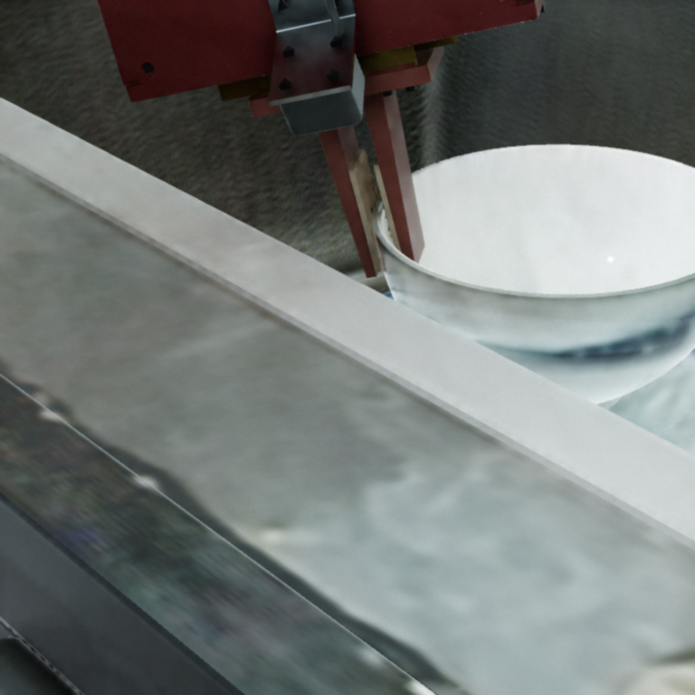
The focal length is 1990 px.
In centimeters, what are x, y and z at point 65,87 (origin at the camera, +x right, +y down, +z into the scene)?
(-11.5, -10.6, 81.1)

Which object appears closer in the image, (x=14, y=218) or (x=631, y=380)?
(x=14, y=218)

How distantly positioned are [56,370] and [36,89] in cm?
42.1

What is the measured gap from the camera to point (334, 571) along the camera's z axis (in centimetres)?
33.2

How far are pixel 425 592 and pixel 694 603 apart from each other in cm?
4.4

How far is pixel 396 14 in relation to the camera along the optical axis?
0.643 meters

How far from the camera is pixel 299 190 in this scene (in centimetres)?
90.3

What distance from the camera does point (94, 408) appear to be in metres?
0.387

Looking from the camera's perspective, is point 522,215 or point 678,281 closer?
point 678,281

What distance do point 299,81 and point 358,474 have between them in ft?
0.945

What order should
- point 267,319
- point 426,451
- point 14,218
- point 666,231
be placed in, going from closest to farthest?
point 426,451 → point 267,319 → point 14,218 → point 666,231

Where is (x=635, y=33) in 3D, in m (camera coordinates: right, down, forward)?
(0.119, -0.129, 0.818)

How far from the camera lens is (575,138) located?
2.829 ft

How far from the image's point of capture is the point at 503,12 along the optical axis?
2.089 ft

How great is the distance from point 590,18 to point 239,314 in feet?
1.470

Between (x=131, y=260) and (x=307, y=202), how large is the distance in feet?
1.491

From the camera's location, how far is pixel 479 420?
0.379 metres

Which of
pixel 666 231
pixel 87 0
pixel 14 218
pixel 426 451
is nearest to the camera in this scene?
pixel 426 451

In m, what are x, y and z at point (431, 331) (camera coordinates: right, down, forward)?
(0.017, -0.003, 0.416)

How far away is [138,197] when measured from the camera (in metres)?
0.488

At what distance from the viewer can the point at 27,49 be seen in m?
0.795

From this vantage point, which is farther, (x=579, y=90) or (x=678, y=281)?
(x=579, y=90)
